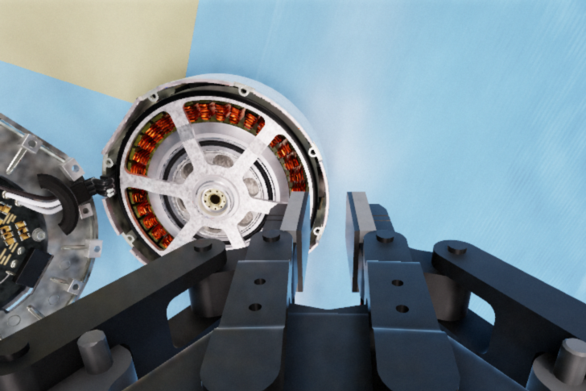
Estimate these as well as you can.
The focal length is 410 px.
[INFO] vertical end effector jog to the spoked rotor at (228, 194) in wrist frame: 4 mm up
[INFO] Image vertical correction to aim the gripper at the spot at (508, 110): up
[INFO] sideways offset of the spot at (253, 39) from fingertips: 33 mm to the left
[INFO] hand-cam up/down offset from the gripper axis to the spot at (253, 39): 61 mm up
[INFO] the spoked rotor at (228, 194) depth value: 169 mm
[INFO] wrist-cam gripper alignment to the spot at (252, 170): 32 mm to the left, then 12 mm up
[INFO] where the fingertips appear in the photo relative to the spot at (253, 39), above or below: below
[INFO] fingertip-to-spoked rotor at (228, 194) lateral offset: 41 mm to the left
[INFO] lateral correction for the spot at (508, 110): 81 mm to the right
